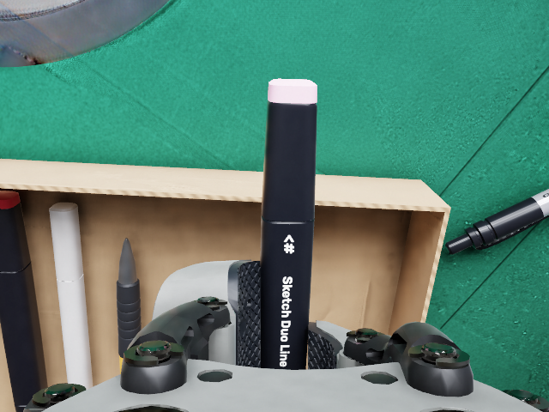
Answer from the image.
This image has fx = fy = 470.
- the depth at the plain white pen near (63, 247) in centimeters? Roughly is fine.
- 22 cm
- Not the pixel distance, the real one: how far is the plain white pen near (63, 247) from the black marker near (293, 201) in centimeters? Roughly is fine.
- 15 cm
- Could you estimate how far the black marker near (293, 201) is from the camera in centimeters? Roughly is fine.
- 13 cm
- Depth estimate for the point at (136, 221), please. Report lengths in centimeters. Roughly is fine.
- 23 cm
